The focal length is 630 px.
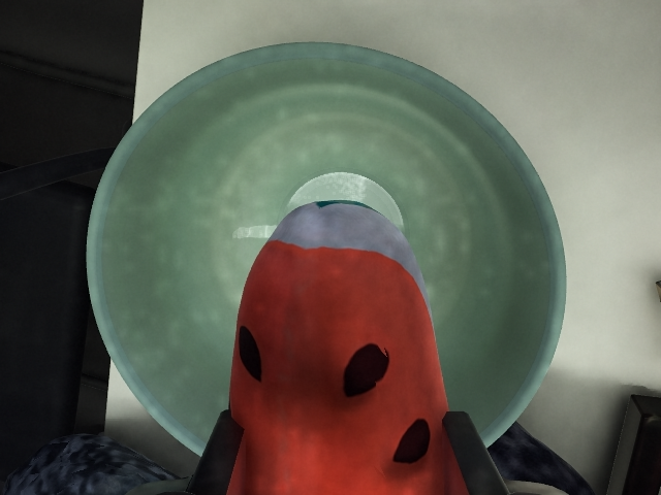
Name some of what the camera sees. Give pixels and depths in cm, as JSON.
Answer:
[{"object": "watermelon slice", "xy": [329, 403], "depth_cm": 11.4}]

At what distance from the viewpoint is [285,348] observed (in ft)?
0.37

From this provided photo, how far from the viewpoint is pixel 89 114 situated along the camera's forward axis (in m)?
1.11

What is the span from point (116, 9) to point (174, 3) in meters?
0.87

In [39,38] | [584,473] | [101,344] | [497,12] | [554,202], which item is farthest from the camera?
[101,344]

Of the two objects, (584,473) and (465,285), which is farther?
(584,473)

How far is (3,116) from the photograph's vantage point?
113.6 centimetres

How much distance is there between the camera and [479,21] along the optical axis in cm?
26.4

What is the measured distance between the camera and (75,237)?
0.76m

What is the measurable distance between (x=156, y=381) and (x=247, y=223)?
83 mm

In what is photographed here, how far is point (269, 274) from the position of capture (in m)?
0.11

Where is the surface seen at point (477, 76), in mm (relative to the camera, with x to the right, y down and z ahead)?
(64, -74, 271)

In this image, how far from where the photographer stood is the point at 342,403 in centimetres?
11.4

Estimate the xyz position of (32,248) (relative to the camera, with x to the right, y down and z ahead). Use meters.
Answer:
(-0.366, 0.001, 0.768)

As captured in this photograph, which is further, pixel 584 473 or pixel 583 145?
pixel 584 473

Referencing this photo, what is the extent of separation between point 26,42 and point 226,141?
3.341 feet

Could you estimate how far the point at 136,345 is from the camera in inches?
9.55

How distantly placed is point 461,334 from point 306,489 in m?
0.16
